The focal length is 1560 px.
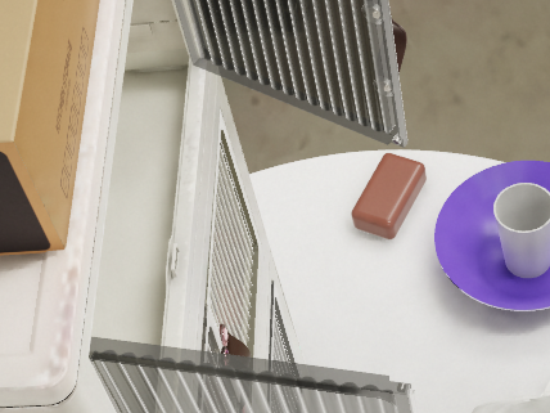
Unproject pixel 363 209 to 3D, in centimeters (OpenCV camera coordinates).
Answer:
(10.2, 0.3, 180.3)

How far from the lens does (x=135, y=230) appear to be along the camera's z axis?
1205mm

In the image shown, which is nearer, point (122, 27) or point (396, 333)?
point (122, 27)

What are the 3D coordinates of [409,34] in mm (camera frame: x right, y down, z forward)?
(258, -331, 2994)

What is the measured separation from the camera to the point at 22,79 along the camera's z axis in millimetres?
801

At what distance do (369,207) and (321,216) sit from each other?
0.239 feet

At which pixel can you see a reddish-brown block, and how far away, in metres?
(379, 210), 1.798 metres

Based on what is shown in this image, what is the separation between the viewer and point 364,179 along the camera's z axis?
1.873 meters

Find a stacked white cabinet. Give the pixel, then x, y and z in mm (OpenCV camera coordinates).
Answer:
(275, 345), at (1, 136, 1525)

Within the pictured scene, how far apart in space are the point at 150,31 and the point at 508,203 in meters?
0.598

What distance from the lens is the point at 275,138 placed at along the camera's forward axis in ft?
9.516

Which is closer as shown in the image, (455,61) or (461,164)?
(461,164)

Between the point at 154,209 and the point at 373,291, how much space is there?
0.607 metres

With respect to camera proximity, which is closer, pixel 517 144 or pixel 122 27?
pixel 122 27

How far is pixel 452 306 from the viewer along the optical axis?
1.748 m

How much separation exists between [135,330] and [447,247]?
67.0 centimetres

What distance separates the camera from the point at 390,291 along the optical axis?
1.774 metres

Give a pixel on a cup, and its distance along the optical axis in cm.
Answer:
[526, 237], 167.2 cm

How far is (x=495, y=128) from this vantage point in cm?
282.5

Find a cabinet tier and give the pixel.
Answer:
[235, 275]

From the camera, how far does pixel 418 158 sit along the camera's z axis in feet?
6.157
